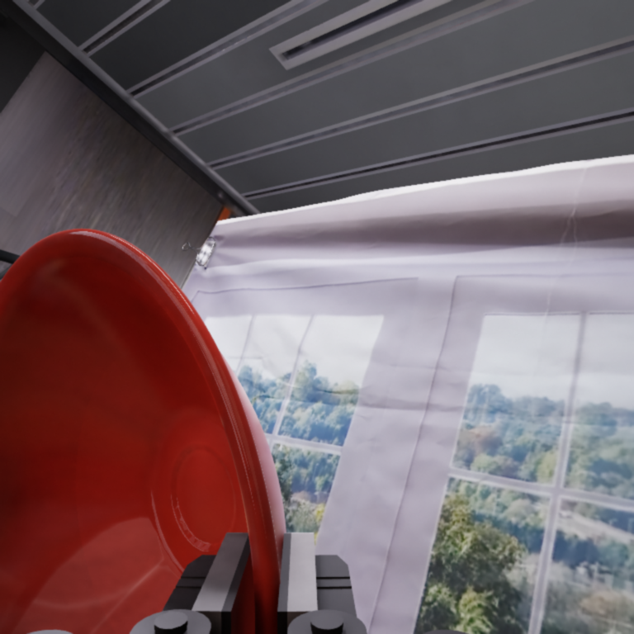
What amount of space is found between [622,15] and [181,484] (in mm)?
1413

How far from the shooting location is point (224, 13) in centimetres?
161.8

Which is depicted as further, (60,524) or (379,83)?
(379,83)

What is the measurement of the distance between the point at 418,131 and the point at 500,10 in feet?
1.563

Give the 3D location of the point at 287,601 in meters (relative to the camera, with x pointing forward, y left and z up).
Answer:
(0.099, 0.005, -0.048)

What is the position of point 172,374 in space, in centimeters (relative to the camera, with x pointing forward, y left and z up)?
(18.9, 4.7, -1.9)

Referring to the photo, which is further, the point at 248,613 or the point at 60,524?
the point at 60,524

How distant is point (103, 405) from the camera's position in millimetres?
208

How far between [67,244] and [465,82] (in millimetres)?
1566

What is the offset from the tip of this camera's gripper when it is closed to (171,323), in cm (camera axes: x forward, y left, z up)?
(3.4, 2.9, 5.7)

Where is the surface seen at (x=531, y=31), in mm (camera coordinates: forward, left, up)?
(1334, -489, 651)

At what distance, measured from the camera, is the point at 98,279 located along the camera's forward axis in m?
0.166

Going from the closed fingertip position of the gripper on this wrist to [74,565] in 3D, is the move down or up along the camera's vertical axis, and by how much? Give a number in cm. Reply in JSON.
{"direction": "down", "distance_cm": 3.0}

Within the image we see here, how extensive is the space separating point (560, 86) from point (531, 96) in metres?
0.078

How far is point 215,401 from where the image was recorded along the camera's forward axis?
116 mm

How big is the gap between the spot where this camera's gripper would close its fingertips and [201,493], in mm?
75

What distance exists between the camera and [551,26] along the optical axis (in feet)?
4.286

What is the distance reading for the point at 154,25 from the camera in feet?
5.769

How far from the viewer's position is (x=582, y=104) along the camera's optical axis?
4.792ft

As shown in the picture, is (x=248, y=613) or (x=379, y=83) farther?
(x=379, y=83)

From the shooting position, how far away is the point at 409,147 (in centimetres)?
183.6

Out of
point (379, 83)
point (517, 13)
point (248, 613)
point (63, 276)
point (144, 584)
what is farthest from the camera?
point (379, 83)

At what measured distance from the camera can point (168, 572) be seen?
20.1cm

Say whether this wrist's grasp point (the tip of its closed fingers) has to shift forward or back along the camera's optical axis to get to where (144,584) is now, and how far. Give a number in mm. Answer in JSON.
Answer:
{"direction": "forward", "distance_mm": 76}

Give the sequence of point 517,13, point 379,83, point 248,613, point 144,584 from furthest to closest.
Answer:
point 379,83, point 517,13, point 144,584, point 248,613

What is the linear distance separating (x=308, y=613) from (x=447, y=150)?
5.996 ft

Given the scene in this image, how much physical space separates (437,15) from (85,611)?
148.2 cm
